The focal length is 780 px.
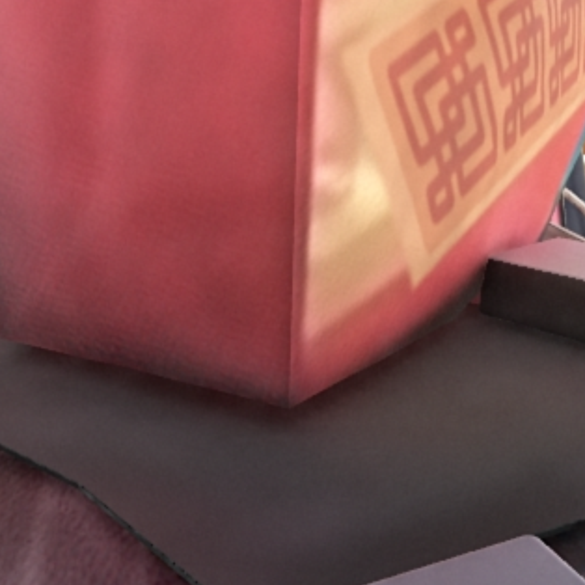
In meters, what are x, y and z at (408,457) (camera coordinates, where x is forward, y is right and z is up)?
(0.262, 0.040, -0.057)

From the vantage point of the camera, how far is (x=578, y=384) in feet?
1.026

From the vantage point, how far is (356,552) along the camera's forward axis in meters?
0.213

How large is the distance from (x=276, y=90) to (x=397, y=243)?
3.14 inches

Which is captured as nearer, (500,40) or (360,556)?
(360,556)

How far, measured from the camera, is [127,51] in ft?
0.886

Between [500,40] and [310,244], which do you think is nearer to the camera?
[310,244]

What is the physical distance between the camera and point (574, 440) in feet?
0.881

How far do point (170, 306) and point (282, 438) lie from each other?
0.209 feet

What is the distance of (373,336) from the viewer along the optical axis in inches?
11.99

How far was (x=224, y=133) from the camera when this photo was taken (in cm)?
26.1

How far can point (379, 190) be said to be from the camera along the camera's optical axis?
0.936 ft

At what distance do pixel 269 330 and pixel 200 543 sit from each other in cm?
8.0

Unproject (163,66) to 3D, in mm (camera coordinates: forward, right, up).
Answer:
(265, -40, 70)

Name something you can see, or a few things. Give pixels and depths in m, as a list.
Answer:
- grey rectangular box [576,282]: 0.348 m

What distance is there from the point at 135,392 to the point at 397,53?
163 mm

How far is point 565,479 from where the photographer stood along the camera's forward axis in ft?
0.801
